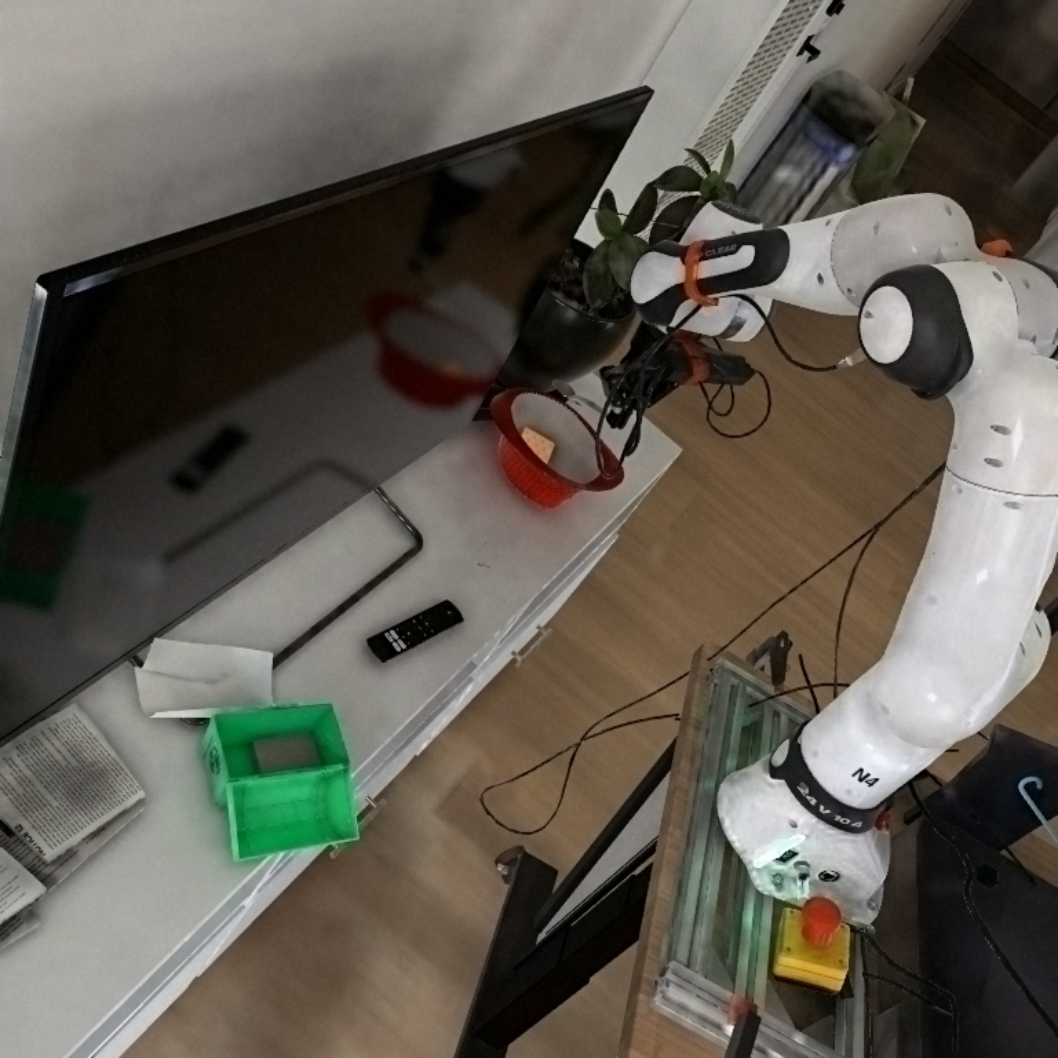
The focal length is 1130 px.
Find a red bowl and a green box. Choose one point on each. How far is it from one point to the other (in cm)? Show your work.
Red bowl: pixel (575, 445), depth ≈ 182.2 cm
Green box: pixel (299, 796), depth ≈ 122.5 cm
Offset in the image plane ≈ 53.3 cm
Depth offset = 182.2 - 122.5 = 59.7 cm
Distance = √(offset in the image plane² + depth offset²) = √(53.3² + 59.7²) = 80.0 cm
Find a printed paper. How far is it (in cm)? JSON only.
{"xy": [19, 850], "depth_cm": 105.1}
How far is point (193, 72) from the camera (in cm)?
100.5
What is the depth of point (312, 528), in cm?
144.2
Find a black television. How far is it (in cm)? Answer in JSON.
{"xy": [108, 485], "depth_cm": 90.9}
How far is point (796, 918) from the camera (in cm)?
122.1
